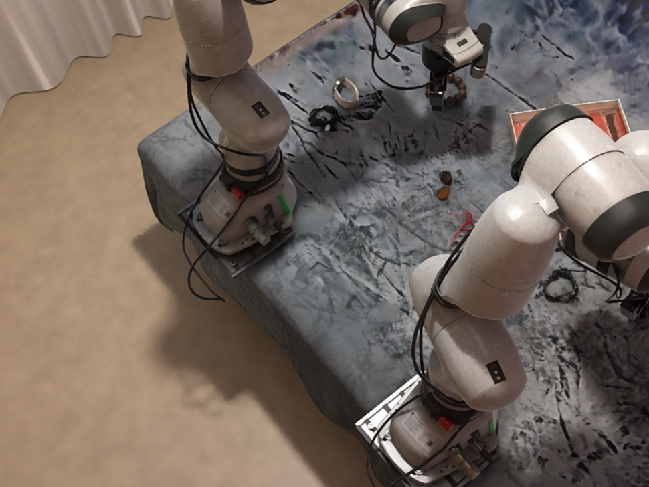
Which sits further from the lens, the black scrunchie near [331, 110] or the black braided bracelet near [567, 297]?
black scrunchie
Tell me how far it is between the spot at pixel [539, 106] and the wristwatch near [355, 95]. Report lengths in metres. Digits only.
0.41
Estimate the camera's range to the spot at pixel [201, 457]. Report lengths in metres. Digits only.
2.23
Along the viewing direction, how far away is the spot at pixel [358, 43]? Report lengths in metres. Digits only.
2.20
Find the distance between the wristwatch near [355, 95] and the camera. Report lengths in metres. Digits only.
2.10
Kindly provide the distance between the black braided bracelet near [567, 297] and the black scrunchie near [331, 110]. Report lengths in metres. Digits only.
0.68
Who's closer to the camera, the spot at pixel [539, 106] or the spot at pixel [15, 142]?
spot at pixel [539, 106]
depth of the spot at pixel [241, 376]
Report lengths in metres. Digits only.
2.33
